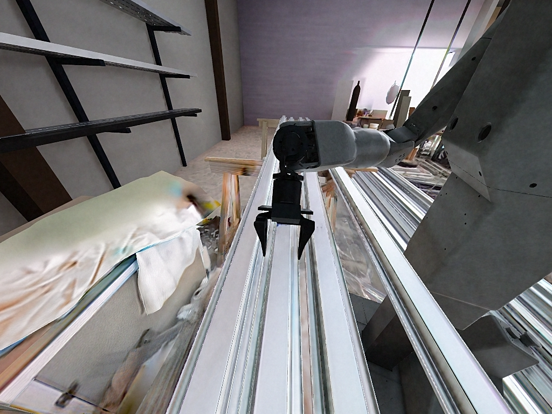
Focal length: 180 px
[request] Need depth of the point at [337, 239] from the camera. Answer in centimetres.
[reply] 179 centimeters or so.
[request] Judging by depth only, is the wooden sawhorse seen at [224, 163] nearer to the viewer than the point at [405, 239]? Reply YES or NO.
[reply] YES
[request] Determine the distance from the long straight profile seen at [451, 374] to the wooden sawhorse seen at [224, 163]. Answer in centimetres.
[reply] About 111 centimeters, straight-line.
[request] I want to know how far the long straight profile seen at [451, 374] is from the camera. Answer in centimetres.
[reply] 25 centimeters from the camera.
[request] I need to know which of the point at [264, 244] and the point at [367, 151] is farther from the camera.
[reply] Farther: the point at [367, 151]
